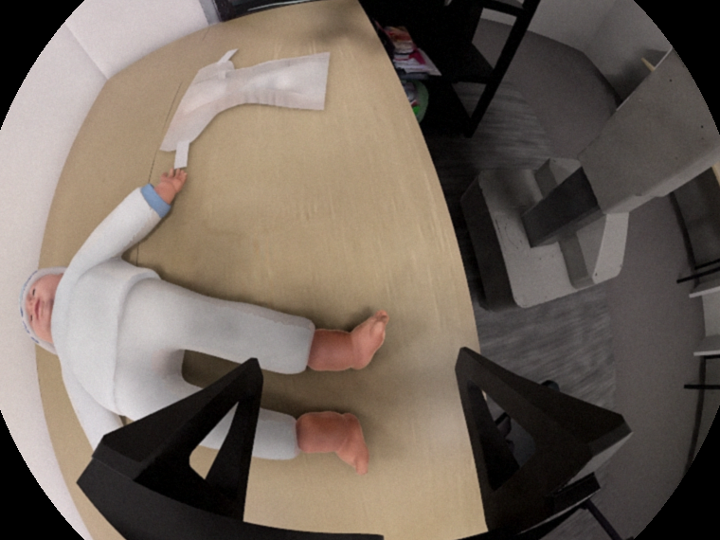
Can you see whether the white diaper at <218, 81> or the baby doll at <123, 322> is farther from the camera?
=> Farther: the white diaper
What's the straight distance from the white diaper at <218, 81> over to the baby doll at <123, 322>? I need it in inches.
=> Roughly 16.7 inches in a straight line.
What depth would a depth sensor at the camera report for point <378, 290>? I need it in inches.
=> Maybe 10.5 inches.
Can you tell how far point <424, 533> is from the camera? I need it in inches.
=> I'd estimate 7.8 inches.
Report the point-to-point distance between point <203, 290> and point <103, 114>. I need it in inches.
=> 25.1 inches
